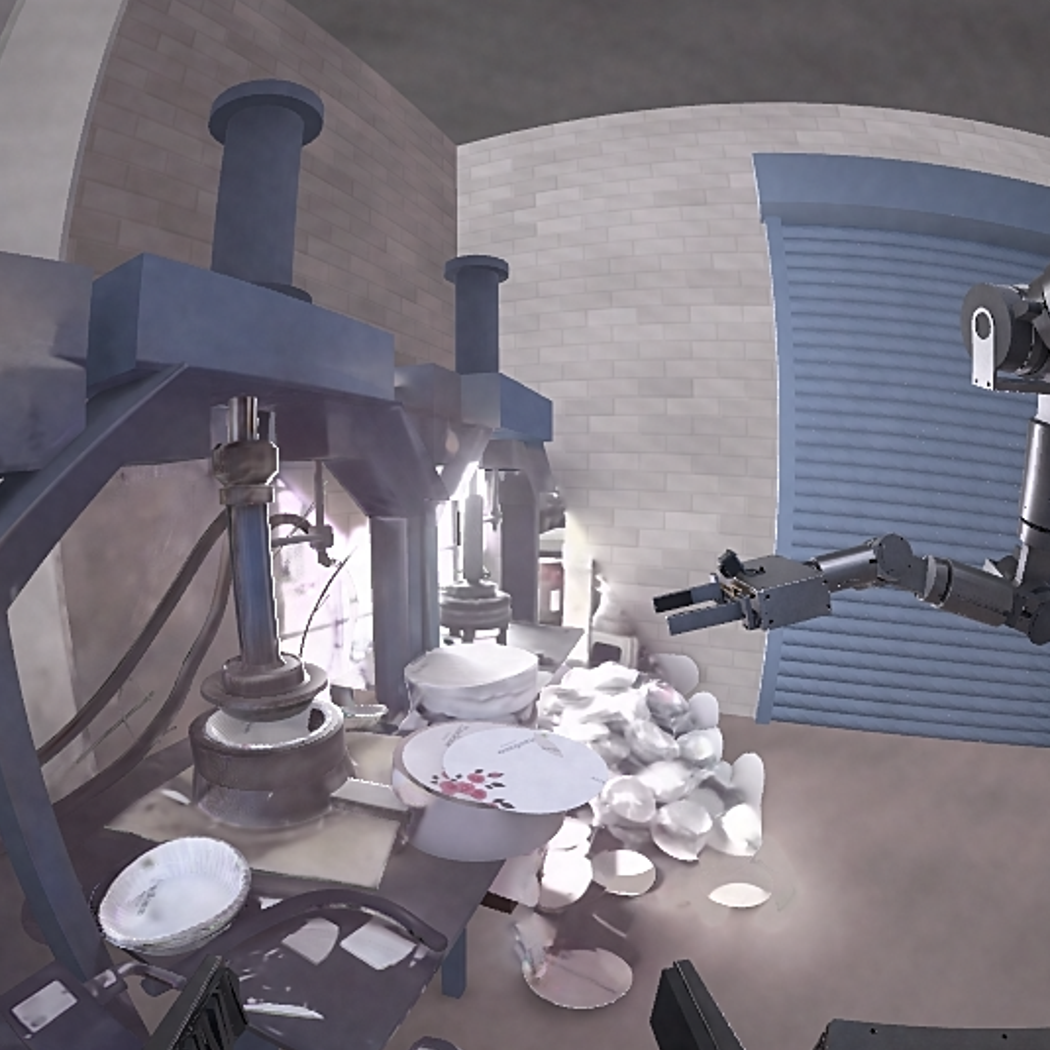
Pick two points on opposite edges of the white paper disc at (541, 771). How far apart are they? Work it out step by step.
True size ~ 19.2 cm
Endpoints: (443, 762), (608, 778)
Apparent size = sqrt((608 - 443)**2 + (778 - 762)**2) = 166 px
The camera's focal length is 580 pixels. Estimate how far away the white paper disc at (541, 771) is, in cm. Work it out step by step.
Distance from the camera = focal length * true size / apparent size = 580 * 19.2 / 166 = 67.1 cm
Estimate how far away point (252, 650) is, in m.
0.651
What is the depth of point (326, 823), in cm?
62.5
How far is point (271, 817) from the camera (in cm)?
61.2
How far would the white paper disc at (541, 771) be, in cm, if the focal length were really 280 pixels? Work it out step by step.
Distance from the camera = focal length * true size / apparent size = 280 * 19.2 / 166 = 32.4 cm
